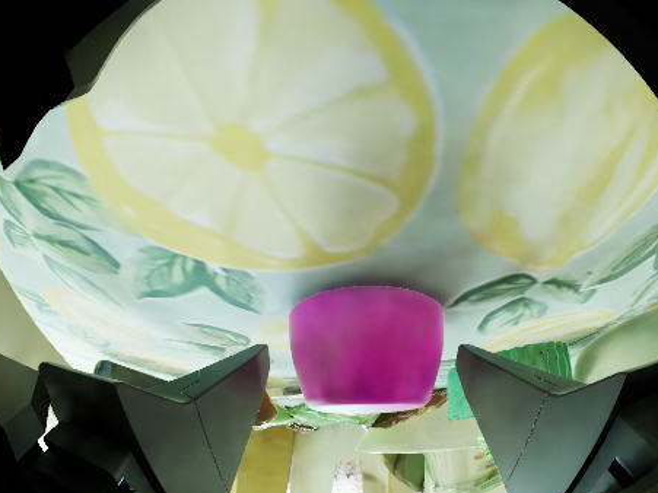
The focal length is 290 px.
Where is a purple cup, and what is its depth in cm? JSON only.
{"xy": [378, 363], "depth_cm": 7.8}
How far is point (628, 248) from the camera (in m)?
0.069
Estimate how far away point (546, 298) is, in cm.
9.8
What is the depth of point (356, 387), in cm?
7.7
